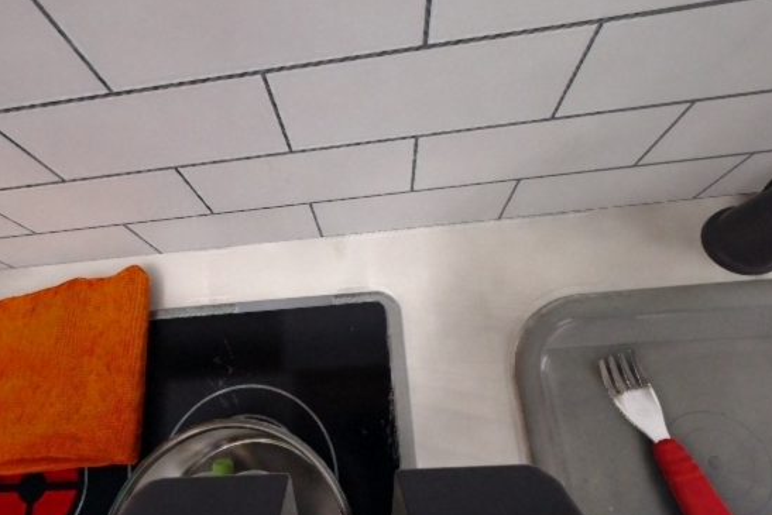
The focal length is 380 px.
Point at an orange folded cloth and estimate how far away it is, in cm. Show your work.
Position in the image: (76, 347)
Edge pixels: (32, 292), (50, 470)
Size in pixels = √((50 − 32)² + (470 − 292)²) = 179 px
Real size ≈ 10.1 cm
Distance = focal length × real size / size in pixels = 380 × 10.1 / 179 = 21.4 cm
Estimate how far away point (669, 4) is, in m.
0.105
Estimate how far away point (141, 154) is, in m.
0.151
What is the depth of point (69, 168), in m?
0.157
